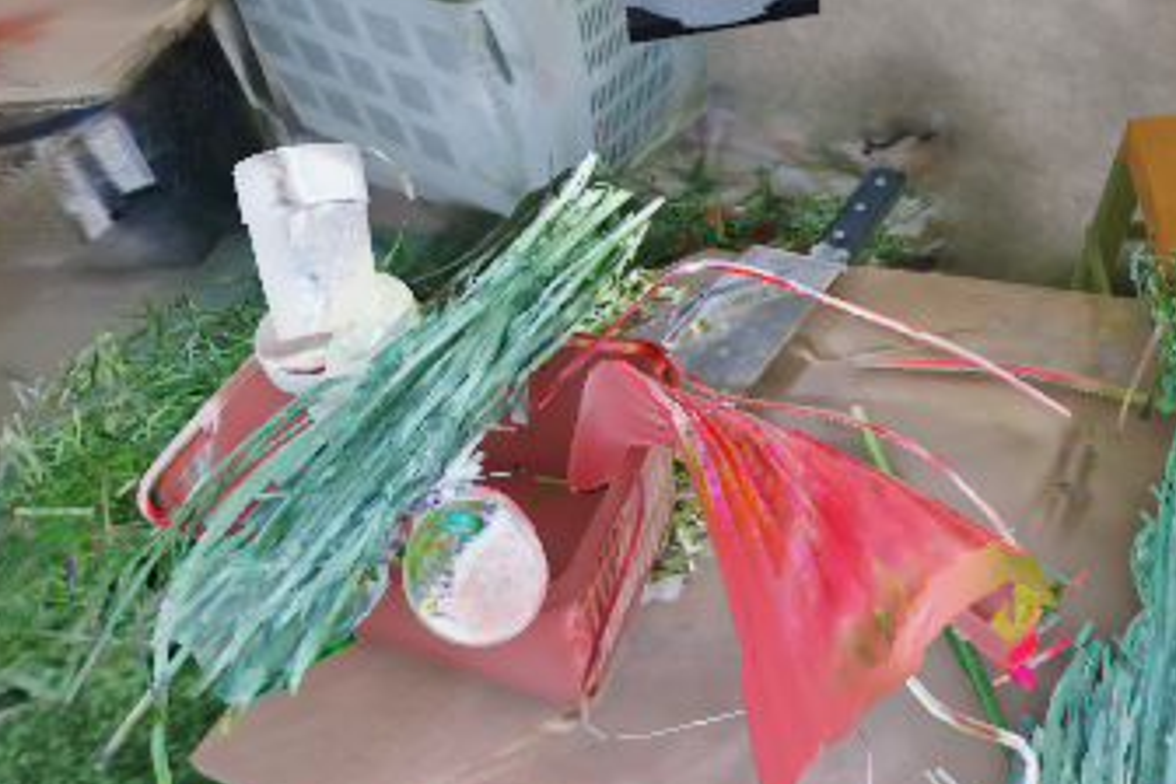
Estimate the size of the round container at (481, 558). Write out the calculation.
True size ~ 5.6 cm
Edge pixels: (441, 504), (507, 636)
Size in pixels = sqrt((507 - 441)**2 + (636 - 504)**2) = 148 px
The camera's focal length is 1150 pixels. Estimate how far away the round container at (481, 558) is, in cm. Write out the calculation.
Distance = focal length * true size / size in pixels = 1150 * 5.6 / 148 = 43.5 cm
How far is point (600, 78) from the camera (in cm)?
140.9
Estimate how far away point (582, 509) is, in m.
0.623
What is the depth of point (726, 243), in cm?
135.8
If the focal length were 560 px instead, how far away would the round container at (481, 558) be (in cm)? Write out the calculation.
Distance = focal length * true size / size in pixels = 560 * 5.6 / 148 = 21.2 cm
